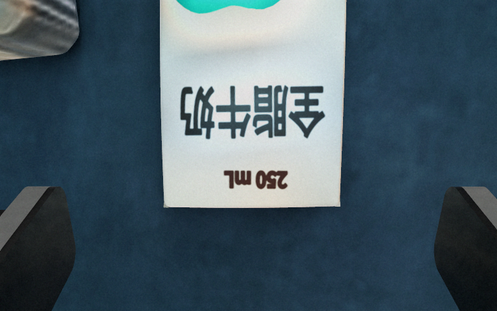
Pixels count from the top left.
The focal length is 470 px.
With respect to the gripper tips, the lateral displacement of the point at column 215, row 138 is 13 millimetres to the left.
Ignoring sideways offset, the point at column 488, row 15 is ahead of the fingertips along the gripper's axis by 111 millimetres.
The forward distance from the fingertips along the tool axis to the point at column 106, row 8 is 113 millimetres.
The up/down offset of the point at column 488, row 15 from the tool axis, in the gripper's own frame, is 26 millimetres up.
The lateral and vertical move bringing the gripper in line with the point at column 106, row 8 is 63 millimetres to the left and 28 millimetres up.
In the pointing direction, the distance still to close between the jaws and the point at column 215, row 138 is 55 millimetres.
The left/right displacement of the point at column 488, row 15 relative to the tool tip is 101 millimetres to the right.
